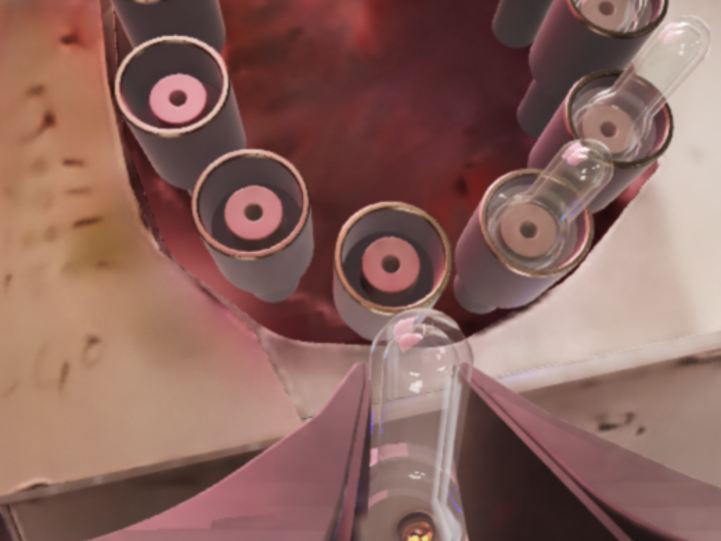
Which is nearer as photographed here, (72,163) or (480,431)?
(480,431)

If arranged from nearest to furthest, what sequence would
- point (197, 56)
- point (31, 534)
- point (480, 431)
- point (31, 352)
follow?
point (480, 431) → point (197, 56) → point (31, 352) → point (31, 534)

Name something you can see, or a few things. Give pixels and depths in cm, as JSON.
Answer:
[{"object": "holder cup", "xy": [253, 230], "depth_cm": 21.8}]

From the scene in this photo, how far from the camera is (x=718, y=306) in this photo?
0.274 meters

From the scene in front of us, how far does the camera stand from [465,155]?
12.55 inches

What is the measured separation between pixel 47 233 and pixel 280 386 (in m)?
0.112

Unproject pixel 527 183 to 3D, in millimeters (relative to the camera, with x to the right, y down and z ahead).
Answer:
(59, -31, 227)

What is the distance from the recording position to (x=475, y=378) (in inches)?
4.02

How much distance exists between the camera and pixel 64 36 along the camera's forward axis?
276mm

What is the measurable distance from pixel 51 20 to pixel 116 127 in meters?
0.057

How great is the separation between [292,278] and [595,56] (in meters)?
0.142

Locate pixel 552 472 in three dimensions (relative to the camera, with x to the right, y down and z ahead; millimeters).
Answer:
(18, 19, 61)

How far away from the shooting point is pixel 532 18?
12.19 inches

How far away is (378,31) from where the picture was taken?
0.337 metres

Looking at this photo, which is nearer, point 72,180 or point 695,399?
point 72,180

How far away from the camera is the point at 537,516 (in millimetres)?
67

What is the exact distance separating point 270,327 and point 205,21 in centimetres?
12.9

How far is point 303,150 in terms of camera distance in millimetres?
316
